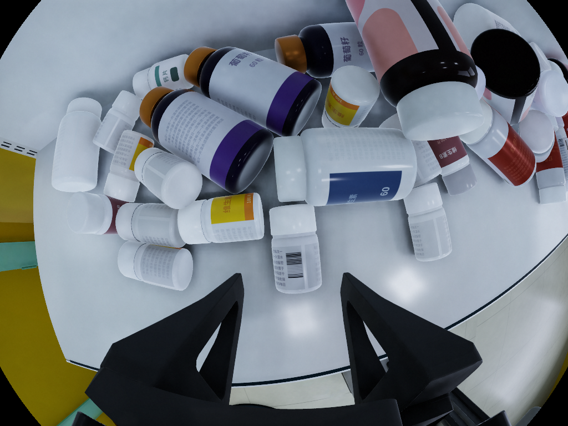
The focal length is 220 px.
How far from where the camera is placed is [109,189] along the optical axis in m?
0.132

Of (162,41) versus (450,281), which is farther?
(450,281)

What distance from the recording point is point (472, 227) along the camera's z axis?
157mm

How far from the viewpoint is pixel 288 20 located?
0.135 metres

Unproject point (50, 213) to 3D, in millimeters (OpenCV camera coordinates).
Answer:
(-282, 1, 161)

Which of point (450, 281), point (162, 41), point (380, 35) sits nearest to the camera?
point (380, 35)

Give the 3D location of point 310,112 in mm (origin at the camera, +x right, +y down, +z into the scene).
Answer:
(20, -75, 154)

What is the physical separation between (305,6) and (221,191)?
0.540 feet

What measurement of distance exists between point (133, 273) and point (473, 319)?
4.764 feet

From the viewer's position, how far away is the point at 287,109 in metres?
0.122

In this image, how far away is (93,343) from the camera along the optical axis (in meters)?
0.151

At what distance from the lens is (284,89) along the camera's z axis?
0.387 ft

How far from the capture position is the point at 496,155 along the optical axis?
13.0 cm

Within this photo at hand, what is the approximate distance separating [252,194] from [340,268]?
0.083 m

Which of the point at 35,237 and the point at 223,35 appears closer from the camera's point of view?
the point at 223,35

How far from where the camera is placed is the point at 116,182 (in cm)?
13.3

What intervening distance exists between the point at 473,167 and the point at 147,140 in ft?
0.969

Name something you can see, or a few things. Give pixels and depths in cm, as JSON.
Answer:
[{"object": "pink label bottle", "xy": [440, 87], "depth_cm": 7.3}, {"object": "small white bottle", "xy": [431, 227], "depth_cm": 12.9}, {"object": "purple label bottle", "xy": [212, 127], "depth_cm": 11.6}]
